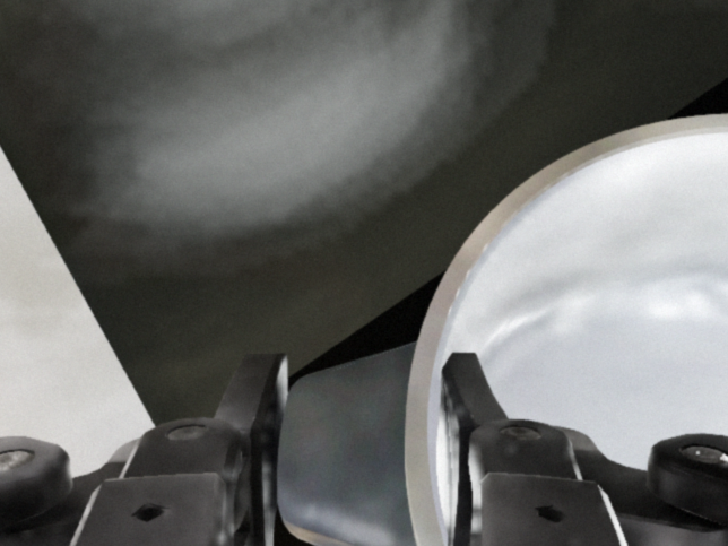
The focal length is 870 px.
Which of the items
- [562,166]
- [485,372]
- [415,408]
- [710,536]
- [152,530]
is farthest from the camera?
[485,372]

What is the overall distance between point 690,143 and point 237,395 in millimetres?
92

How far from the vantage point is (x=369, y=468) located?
0.419ft

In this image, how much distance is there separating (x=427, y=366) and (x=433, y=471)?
0.051 feet

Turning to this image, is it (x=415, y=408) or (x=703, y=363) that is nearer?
(x=415, y=408)

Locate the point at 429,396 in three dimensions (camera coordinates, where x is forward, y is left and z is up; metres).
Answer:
(0.127, -0.009, -0.018)

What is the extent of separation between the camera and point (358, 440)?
13.0 cm

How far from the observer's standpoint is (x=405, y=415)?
131 millimetres

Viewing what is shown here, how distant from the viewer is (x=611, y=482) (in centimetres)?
9.9

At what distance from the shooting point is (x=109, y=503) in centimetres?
7.2

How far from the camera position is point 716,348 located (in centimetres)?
19.4

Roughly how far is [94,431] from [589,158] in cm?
10.2

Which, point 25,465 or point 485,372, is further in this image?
point 485,372

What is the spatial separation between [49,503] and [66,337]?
0.05 meters

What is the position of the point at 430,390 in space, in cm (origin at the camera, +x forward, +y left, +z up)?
(12.9, -1.0, -1.7)

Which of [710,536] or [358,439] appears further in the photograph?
[358,439]

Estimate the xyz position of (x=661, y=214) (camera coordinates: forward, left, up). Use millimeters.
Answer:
(171, -59, 12)

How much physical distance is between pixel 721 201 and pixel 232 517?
121 millimetres

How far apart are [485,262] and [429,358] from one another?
2.1 cm

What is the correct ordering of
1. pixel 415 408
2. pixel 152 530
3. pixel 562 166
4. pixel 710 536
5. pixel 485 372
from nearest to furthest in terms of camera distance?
1. pixel 152 530
2. pixel 710 536
3. pixel 415 408
4. pixel 562 166
5. pixel 485 372

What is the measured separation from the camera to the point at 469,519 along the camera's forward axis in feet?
0.35

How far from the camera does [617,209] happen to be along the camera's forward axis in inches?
6.50

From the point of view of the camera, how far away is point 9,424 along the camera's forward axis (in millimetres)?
142
